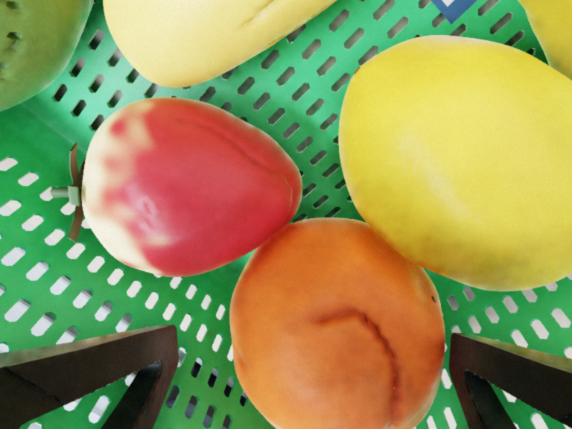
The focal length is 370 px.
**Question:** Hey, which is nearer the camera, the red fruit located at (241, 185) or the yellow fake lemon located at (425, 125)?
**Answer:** The yellow fake lemon

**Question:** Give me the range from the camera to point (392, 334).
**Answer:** About 94 mm

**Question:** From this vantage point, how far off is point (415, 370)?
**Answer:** About 95 mm

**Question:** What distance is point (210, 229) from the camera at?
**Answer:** About 100 mm

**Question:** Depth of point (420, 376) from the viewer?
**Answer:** About 96 mm

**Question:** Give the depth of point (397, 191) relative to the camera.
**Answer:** About 84 mm

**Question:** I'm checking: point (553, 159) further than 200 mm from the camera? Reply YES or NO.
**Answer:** NO

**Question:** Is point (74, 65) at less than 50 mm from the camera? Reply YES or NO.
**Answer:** NO

